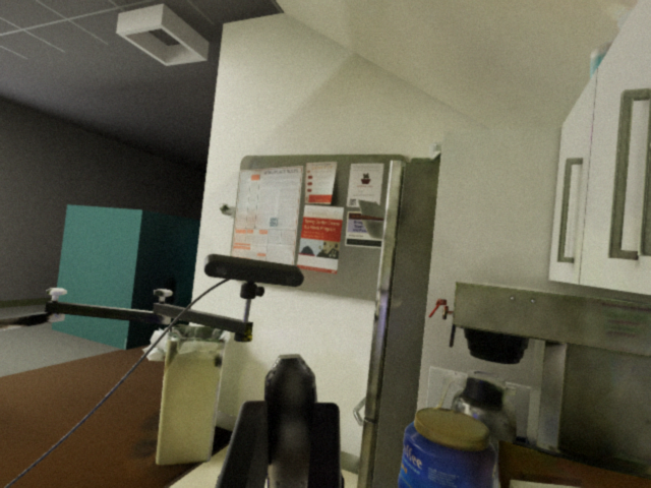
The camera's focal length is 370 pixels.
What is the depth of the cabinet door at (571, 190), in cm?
90.3
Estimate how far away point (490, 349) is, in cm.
90.0
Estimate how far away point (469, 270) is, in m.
1.151
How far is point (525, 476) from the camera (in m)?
0.756
